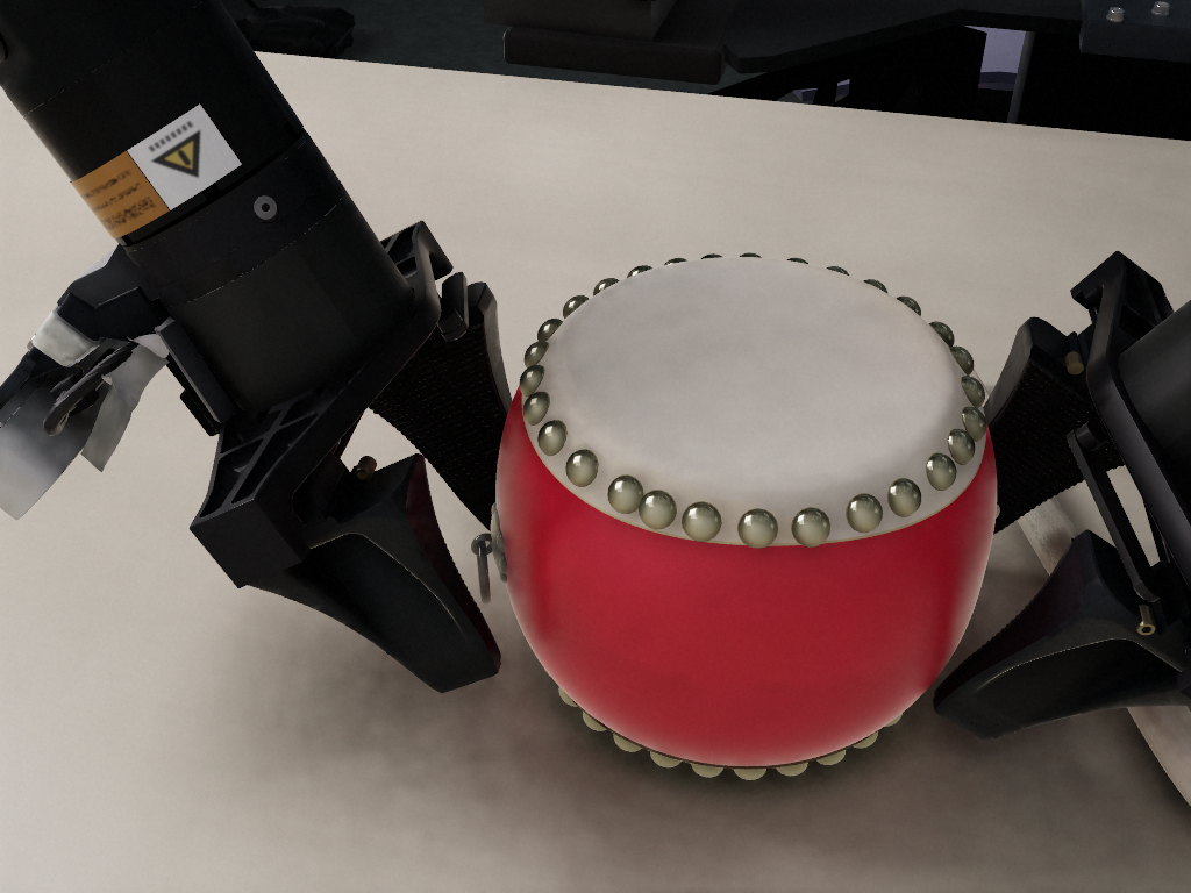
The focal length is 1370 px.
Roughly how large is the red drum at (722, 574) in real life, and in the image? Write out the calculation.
Real size ≈ 14.5 cm
Edges: (669, 767), (809, 265)
Apparent size = √((809 - 669)² + (767 - 265)²) = 521 px
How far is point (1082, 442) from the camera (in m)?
0.350
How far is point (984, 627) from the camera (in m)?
0.432
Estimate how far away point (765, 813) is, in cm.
37.8
